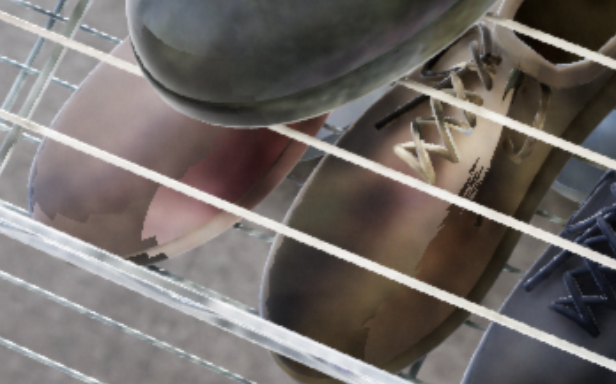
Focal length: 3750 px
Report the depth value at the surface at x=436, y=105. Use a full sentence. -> Looking through the camera, the surface at x=436, y=105 is about 1.58 m away.
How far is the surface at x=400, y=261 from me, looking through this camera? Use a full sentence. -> The surface at x=400, y=261 appears at a camera distance of 1.59 m.
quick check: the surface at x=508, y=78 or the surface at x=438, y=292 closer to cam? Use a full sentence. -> In the depth comparison of the surface at x=508, y=78 and the surface at x=438, y=292, the closer one is the surface at x=438, y=292.
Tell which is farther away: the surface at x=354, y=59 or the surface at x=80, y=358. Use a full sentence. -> Of the pair the surface at x=354, y=59 and the surface at x=80, y=358, the one farther out is the surface at x=80, y=358.
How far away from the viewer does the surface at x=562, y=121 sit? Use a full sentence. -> The z-distance from the camera to the surface at x=562, y=121 is 1.63 m.
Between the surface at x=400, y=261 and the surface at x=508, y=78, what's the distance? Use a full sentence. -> The 3D distance between the surface at x=400, y=261 and the surface at x=508, y=78 comes to 0.09 m.
